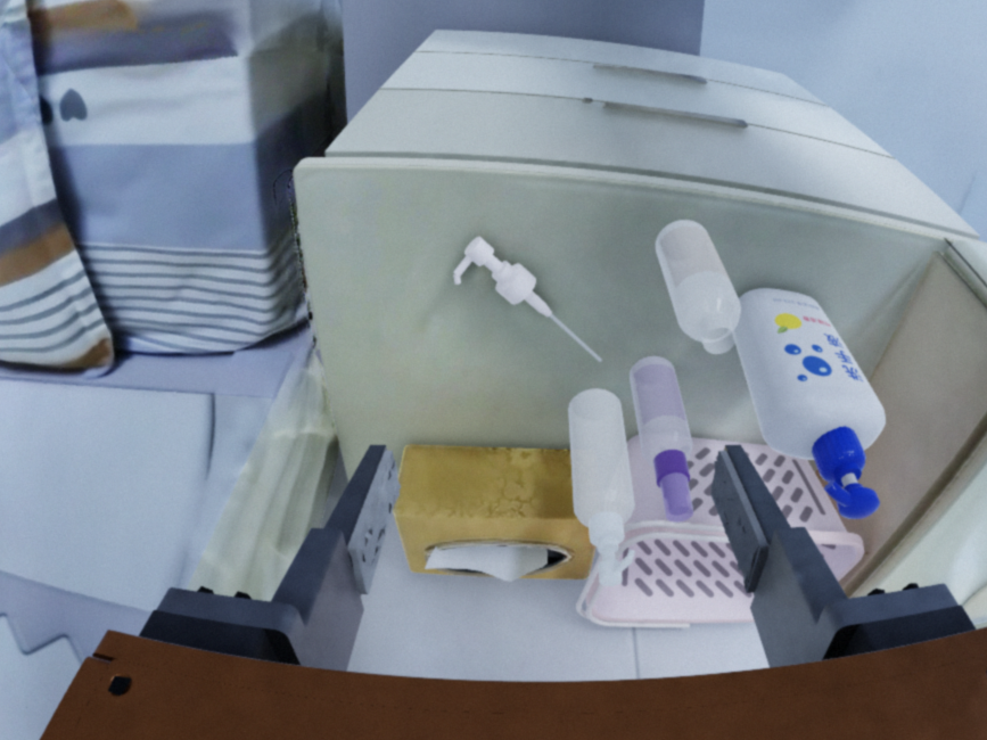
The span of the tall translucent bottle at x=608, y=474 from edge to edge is 0.04 m.
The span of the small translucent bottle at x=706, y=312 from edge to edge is 0.04 m.
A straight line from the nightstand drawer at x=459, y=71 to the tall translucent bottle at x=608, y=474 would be 0.45 m long.
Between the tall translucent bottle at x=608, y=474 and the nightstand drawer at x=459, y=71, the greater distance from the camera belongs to the nightstand drawer.
